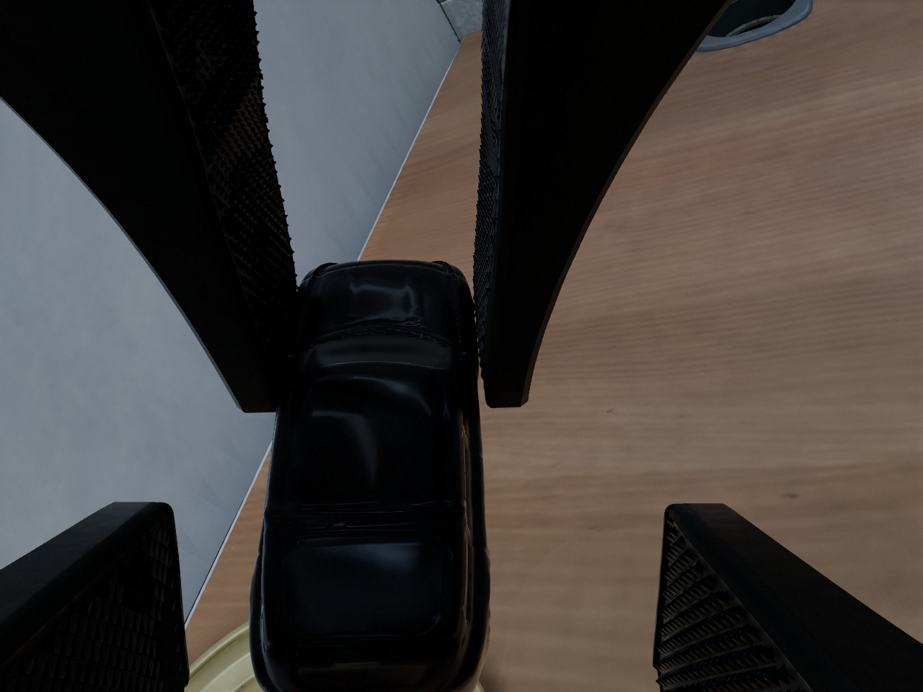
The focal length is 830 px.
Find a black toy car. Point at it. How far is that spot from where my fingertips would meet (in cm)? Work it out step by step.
Where the fingertips would meet: pixel (428, 575), depth ≈ 8.9 cm
Black toy car: pixel (399, 457), depth ≈ 9.5 cm
Ahead = object depth − fingertip depth = 9.5 − 8.9 = 0.6 cm
Right of the fingertips ≈ -0.4 cm
Down from the fingertips ≈ -1.2 cm
Total distance = √(ahead² + right² + down²) = √(0.6² + (-0.4)² + (-1.2)²) = 1.4 cm
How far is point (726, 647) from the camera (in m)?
0.07
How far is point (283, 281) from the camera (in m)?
0.12
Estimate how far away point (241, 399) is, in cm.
11.1
